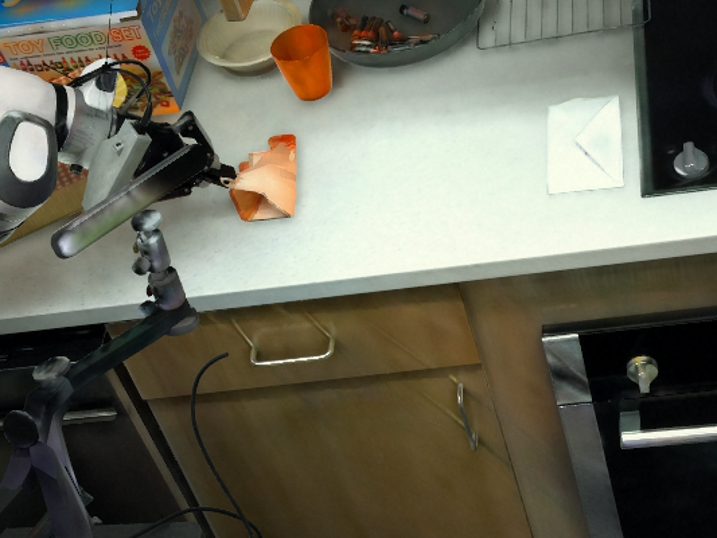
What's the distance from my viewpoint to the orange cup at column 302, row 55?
About 2.33 m.

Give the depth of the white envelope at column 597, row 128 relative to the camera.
About 2.13 m.

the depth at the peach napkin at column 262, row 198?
About 2.19 m.

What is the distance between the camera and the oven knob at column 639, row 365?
About 2.10 m.

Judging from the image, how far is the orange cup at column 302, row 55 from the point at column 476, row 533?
About 0.71 m.

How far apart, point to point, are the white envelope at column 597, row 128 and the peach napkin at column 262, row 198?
About 0.43 m.

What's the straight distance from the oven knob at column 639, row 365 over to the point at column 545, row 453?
About 0.26 m.

